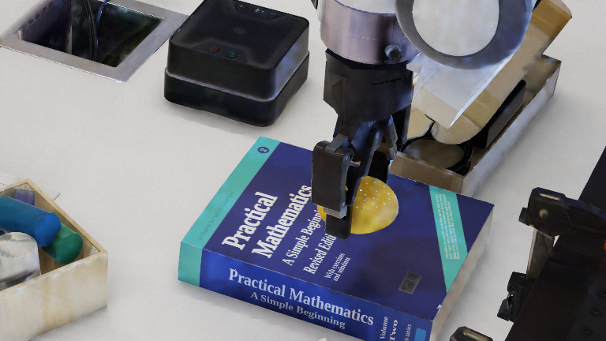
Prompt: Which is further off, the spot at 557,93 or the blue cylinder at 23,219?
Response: spot at 557,93

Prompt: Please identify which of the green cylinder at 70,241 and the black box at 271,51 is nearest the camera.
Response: green cylinder

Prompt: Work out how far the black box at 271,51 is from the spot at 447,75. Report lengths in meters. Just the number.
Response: 0.44

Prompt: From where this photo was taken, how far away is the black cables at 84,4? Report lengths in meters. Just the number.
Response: 2.01

